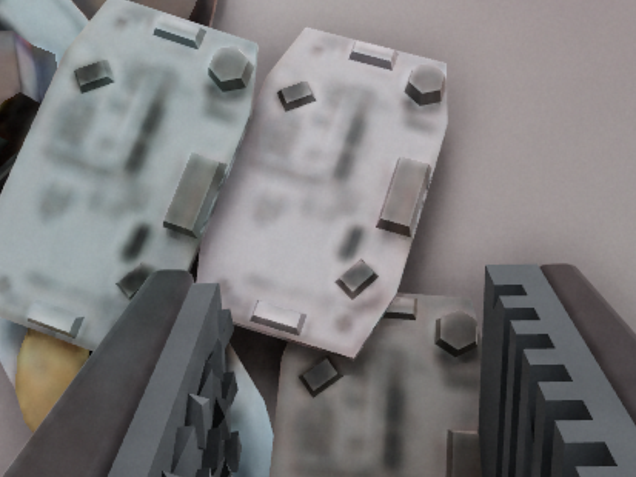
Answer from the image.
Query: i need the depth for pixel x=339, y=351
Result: 70mm
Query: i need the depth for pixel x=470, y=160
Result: 82mm
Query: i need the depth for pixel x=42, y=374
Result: 71mm
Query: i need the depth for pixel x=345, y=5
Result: 88mm
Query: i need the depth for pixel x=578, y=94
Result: 84mm
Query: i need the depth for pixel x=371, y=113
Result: 78mm
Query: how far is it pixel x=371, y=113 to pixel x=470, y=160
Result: 12mm
